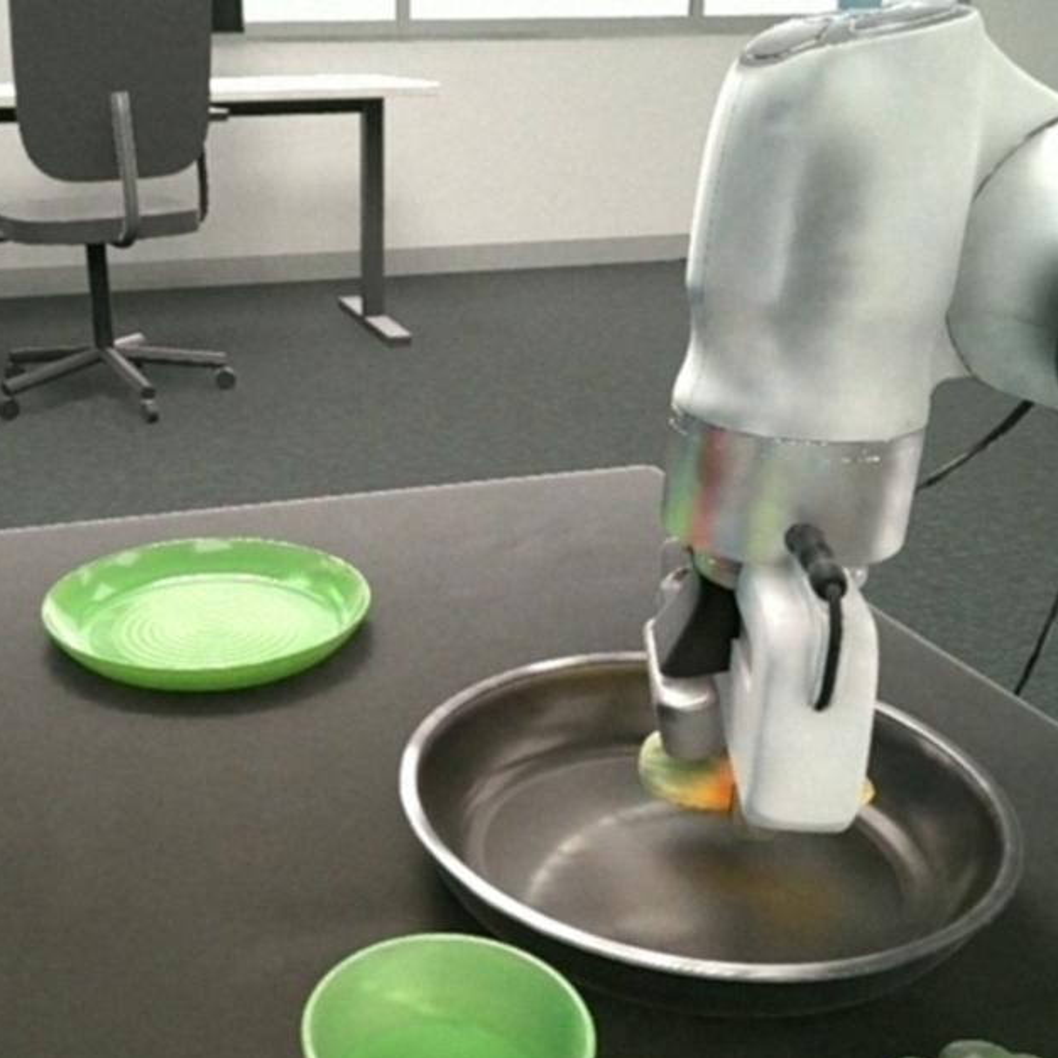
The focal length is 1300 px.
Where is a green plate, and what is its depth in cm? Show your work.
Position in the image: (205, 594)
Edge pixels: (42, 614), (364, 614)
Size in the image = 364 - 42 = 322 px
True size ≈ 18.4 cm
Distance = focal length × true size / size in the image = 1300 × 18.4 / 322 = 74.3 cm
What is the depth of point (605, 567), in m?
0.840
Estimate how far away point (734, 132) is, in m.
0.419
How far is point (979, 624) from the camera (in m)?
2.080
